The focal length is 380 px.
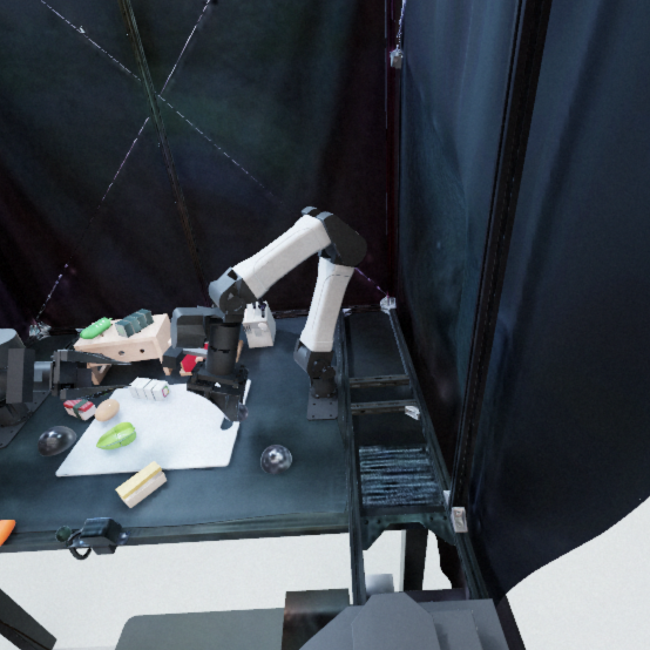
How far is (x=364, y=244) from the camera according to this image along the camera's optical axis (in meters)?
0.763

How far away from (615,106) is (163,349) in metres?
1.015

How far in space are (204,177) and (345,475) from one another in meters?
0.871

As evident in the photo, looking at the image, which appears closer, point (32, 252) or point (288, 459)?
point (288, 459)

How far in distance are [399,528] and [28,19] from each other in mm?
1349

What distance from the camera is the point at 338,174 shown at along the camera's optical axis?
107.6cm

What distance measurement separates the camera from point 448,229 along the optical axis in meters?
0.813

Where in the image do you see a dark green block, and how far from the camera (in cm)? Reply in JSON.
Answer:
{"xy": [142, 320], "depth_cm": 101.8}

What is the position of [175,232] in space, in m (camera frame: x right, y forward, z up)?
(-0.446, 1.161, 0.273)

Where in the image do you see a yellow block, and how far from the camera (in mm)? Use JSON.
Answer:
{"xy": [143, 476], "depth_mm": 714}

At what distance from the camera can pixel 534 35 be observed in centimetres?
30.3

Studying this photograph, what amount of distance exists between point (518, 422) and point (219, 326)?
1.661 ft

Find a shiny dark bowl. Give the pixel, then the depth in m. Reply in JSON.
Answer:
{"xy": [47, 446], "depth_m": 0.822}

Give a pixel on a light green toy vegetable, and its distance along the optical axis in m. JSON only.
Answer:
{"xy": [126, 437], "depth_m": 0.809}

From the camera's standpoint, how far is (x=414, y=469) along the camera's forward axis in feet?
2.338

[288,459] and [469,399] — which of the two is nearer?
[469,399]

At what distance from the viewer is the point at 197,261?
117.8cm

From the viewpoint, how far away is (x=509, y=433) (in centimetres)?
46.9

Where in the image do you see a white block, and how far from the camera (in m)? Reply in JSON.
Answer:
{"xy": [157, 393], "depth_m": 0.931}

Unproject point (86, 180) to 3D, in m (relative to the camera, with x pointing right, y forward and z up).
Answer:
(-0.660, 1.089, 0.399)

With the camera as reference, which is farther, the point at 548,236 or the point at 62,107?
the point at 62,107

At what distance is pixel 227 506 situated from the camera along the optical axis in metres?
0.681
